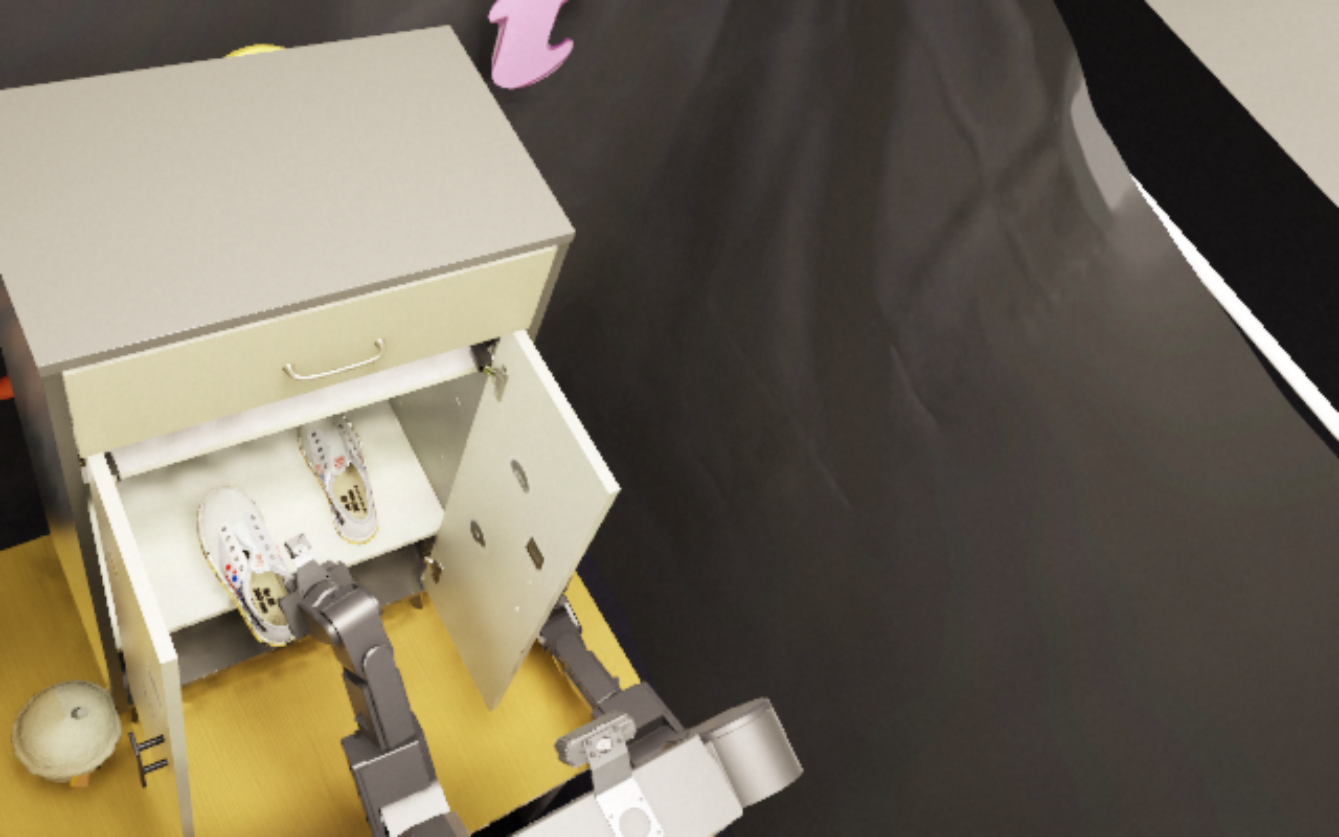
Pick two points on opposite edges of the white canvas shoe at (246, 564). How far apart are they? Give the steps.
Physical span ≈ 24.6 cm
Endpoints: (211, 490), (285, 644)
Span in the image = √((285 - 211)² + (644 - 490)²) = 171 px
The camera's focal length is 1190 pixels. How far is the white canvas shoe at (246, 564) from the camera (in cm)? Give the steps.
Distance from the camera = focal length × physical span / span in the image = 1190 × 24.6 / 171 = 171.2 cm
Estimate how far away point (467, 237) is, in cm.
125.2
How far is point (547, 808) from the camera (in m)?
2.77
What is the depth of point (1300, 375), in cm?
146.9
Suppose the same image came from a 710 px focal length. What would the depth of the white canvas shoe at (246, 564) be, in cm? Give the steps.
Distance from the camera = focal length × physical span / span in the image = 710 × 24.6 / 171 = 102.1 cm
